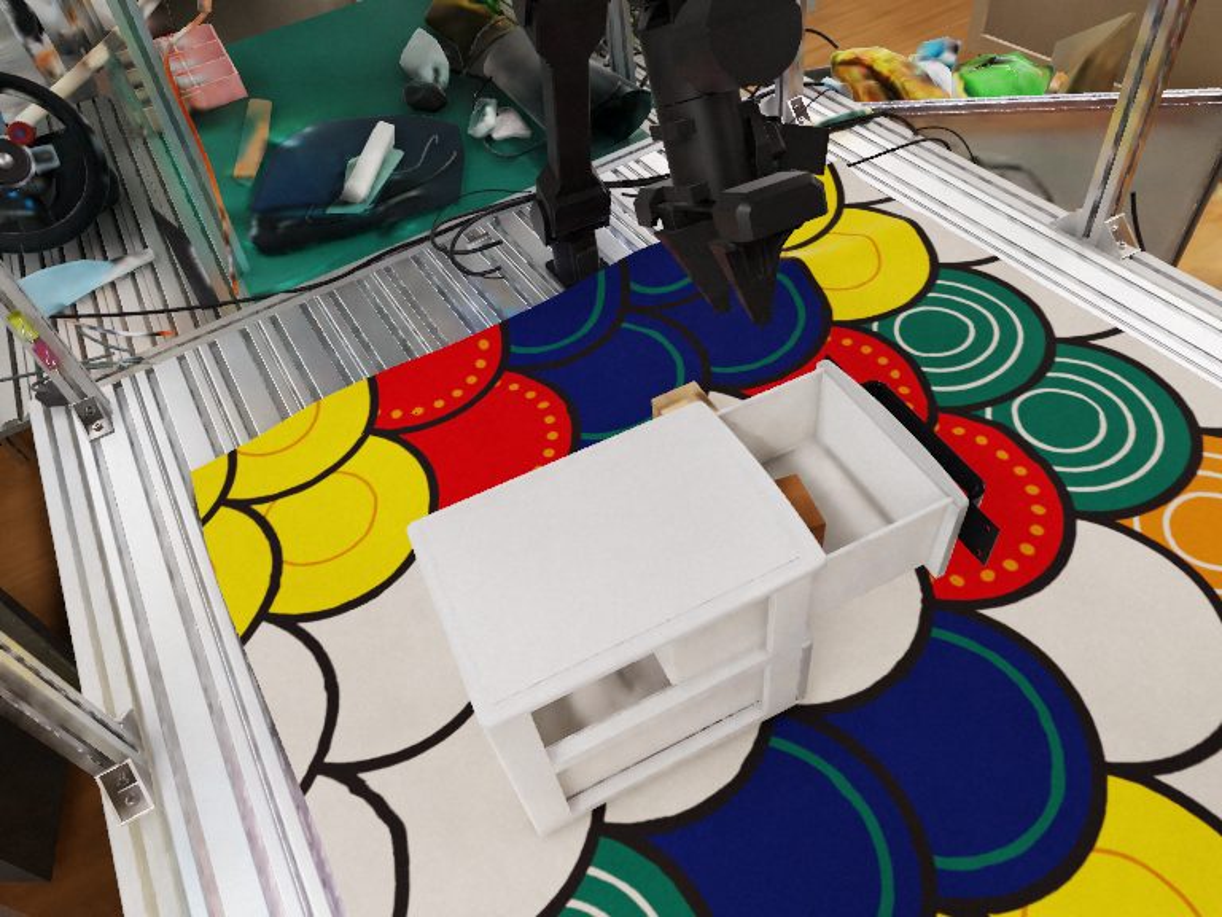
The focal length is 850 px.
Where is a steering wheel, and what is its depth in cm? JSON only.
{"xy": [54, 164], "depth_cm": 125.6}
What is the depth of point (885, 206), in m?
1.107
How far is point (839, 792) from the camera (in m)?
0.636
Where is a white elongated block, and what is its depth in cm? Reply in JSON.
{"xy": [354, 187], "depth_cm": 130.2}
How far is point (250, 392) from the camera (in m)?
1.009
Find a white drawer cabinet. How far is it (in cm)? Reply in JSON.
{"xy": [667, 543], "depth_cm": 55.8}
